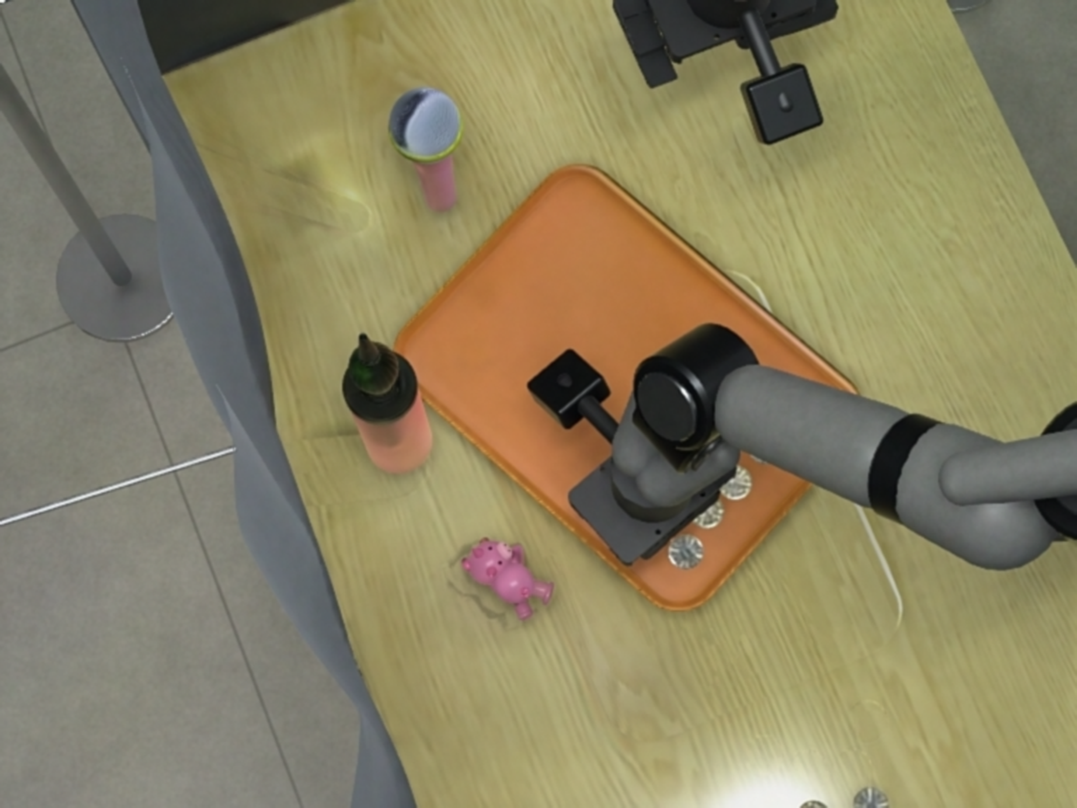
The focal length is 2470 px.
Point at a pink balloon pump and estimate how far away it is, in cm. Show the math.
Pixel: (397, 434)
Edges: (352, 413), (418, 391)
Size in the image = sqrt((418 - 352)^2 + (413 - 391)^2) = 70 px
Physical size ≈ 4.7 cm
Distance from the camera = focal length * physical size / size in the image = 2470 * 4.7 / 70 = 165.8 cm
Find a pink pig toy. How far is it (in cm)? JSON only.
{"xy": [498, 560], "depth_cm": 175.9}
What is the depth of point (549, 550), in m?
1.786
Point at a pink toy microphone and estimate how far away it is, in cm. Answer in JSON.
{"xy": [428, 121], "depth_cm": 168.2}
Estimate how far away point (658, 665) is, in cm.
176.3
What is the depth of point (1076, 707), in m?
1.748
